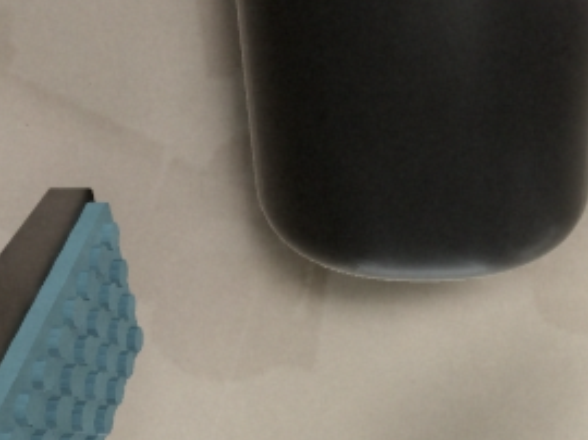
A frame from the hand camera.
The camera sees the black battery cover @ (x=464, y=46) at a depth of 107 mm.
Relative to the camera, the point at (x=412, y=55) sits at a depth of 108 mm.
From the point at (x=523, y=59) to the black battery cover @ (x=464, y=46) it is 8 mm.
